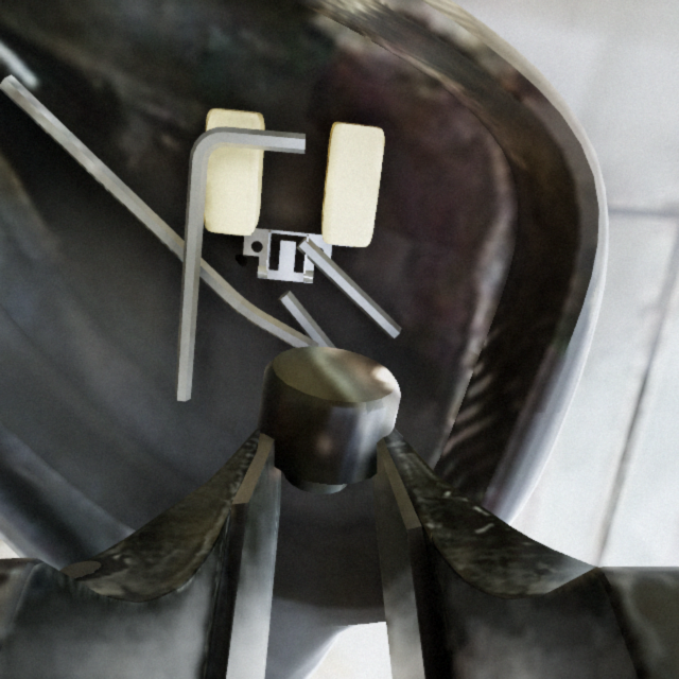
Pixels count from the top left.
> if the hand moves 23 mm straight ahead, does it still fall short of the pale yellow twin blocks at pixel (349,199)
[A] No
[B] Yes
[B]
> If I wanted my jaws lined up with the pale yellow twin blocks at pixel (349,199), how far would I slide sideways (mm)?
7 mm right
